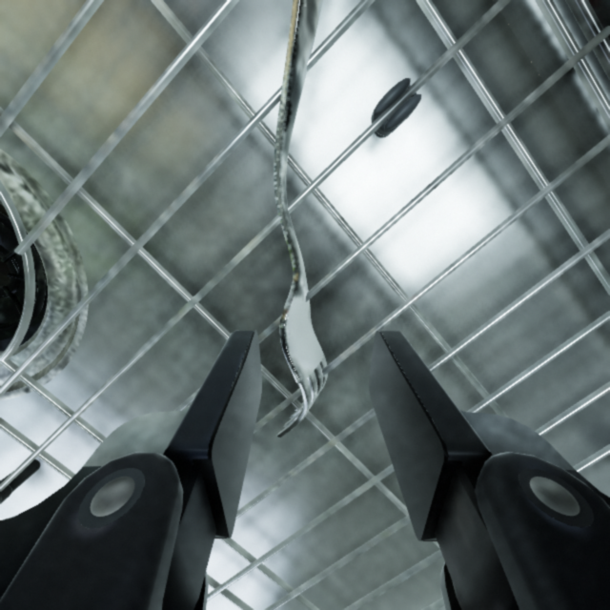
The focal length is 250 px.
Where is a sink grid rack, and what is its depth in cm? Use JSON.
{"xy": [400, 106], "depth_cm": 8.0}
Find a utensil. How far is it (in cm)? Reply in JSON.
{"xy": [301, 335], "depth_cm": 9.2}
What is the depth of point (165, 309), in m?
0.119
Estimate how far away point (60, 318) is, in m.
0.124
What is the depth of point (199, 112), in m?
0.099
